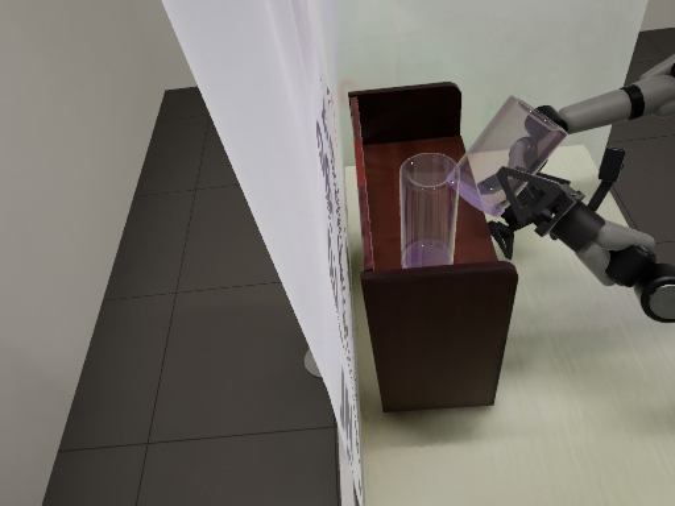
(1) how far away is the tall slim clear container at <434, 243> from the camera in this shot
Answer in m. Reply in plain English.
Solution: It's about 0.68 meters away.
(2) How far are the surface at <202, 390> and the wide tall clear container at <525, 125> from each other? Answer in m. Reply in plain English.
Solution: That's roughly 1.47 meters.
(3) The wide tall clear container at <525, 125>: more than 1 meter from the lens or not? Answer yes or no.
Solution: no
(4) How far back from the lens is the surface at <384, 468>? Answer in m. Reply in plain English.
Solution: It's about 0.86 meters away.
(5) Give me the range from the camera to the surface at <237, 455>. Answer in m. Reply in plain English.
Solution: Depth: 1.66 meters.
